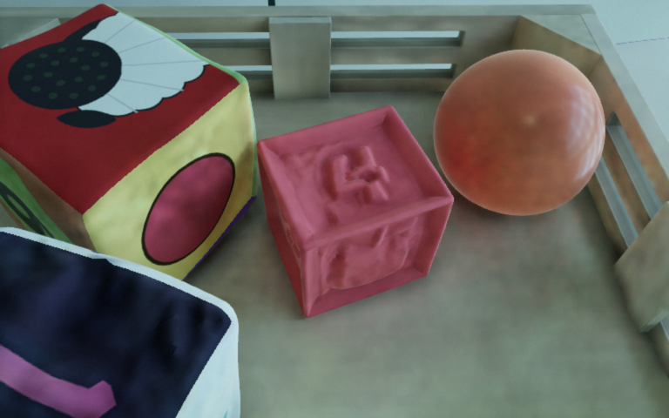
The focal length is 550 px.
Operator: I want the one farther from the camera, the red block at column 346, row 219 or the spot at column 91, row 195.
Robot: That would be the red block at column 346, row 219.
Operator: Please determine how far apart the spot at column 517, row 202 and the spot at column 317, row 120 are. Measure in centimetres. A rough figure will do.
Robot: About 12 centimeters apart.
Operator: Could you estimate how far the spot at column 434, row 41 is from the camera (centimetres)? A rough figure will do.
Robot: 29 centimeters or so.
